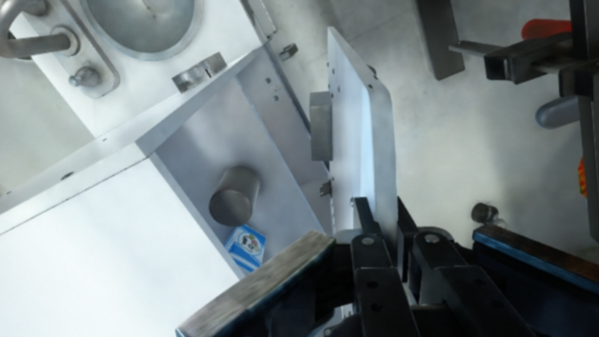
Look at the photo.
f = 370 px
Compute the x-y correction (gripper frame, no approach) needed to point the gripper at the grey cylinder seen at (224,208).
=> 114 mm left, 83 mm down
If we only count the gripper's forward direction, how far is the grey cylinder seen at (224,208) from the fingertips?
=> 174 mm
